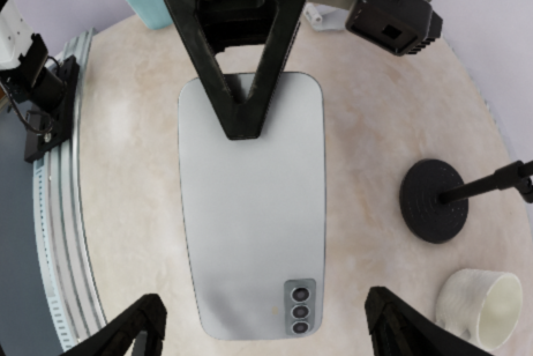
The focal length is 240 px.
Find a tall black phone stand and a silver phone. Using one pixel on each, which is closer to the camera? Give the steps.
Tall black phone stand: pixel (421, 192), depth ≈ 26.4 cm
Silver phone: pixel (240, 230), depth ≈ 11.7 cm
Depths: 11.7 < 26.4
Answer: silver phone
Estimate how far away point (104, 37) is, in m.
0.35
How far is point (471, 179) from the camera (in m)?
0.29
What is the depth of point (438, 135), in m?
0.30
